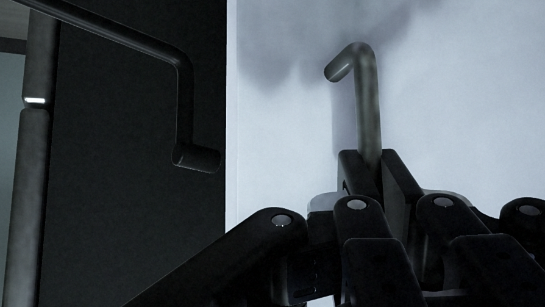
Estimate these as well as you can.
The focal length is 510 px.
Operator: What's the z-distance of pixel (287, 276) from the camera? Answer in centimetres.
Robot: 11.8 centimetres
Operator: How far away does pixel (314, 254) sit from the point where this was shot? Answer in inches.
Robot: 4.7 inches
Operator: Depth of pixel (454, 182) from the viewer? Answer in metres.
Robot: 0.200 metres
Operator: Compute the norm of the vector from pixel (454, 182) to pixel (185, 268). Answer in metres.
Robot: 0.133 metres
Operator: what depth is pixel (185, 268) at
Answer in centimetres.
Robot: 10.2 centimetres
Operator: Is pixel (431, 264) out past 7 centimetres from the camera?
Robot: yes
